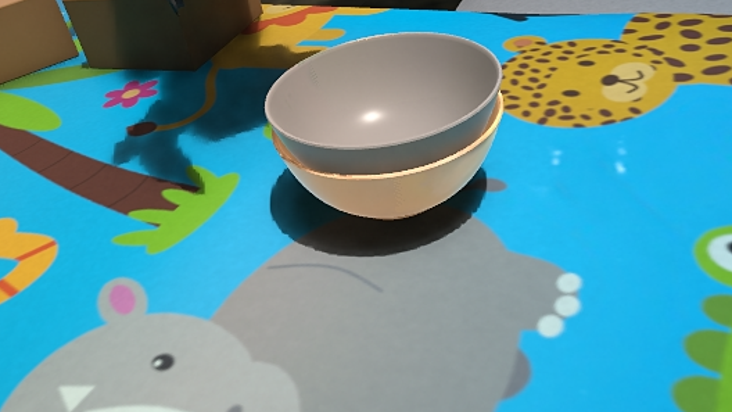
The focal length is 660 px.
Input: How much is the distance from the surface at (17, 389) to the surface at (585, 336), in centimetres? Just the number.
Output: 16.7
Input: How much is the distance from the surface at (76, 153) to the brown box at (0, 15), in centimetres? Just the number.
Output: 14.0
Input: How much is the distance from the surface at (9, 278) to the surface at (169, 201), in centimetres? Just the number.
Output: 6.7
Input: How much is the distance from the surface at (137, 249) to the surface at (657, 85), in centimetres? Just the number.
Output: 21.7
